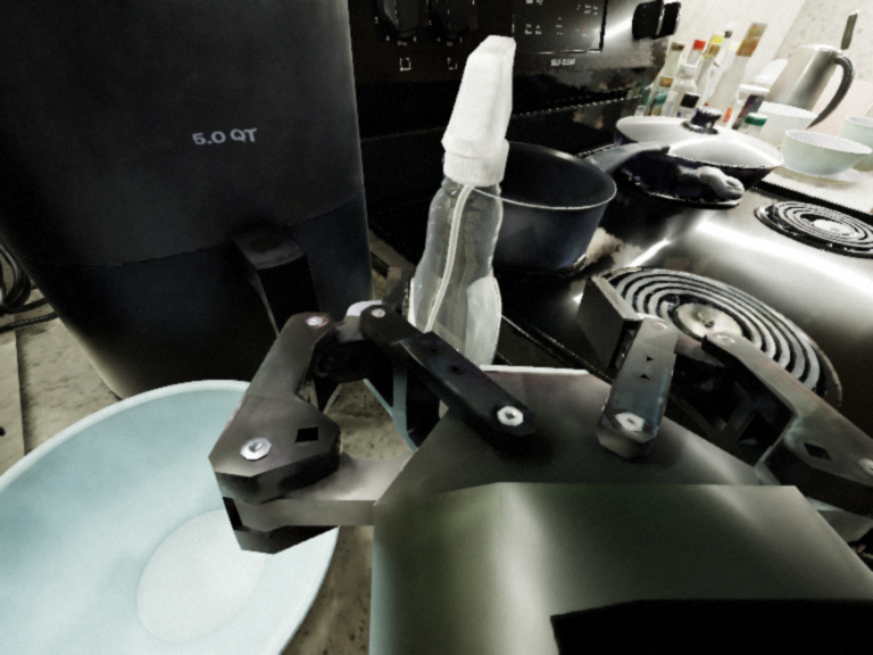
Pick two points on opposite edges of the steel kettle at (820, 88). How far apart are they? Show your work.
Real size ~ 19.0 cm
Endpoints: (785, 66), (840, 101)
Size in the image = sqrt((840 - 785)**2 + (101 - 66)**2) = 65 px
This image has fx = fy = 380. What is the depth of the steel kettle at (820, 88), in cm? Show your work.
Depth = focal length * real size / size in the image = 380 * 19.0 / 65 = 111.1 cm
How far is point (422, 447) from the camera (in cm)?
8.0
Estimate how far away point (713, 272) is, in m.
0.483
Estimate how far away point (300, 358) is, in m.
0.096
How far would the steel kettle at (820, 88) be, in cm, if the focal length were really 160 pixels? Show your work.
Depth = focal length * real size / size in the image = 160 * 19.0 / 65 = 46.8 cm
